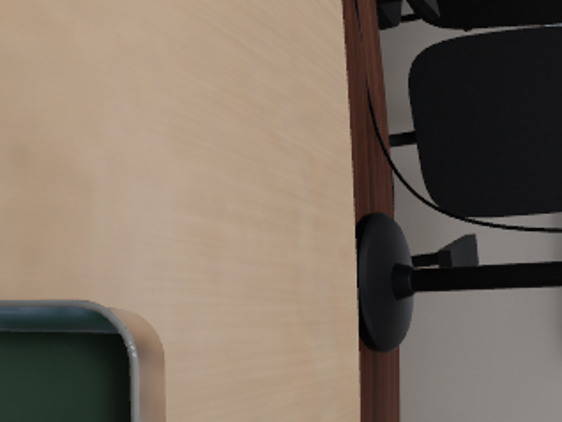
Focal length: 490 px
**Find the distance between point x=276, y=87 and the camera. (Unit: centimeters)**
26

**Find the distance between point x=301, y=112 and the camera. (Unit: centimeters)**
28

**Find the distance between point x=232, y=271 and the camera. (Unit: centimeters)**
21

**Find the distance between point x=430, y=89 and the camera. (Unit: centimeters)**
115

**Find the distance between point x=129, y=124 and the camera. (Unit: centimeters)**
18

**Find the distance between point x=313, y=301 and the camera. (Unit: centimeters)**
27

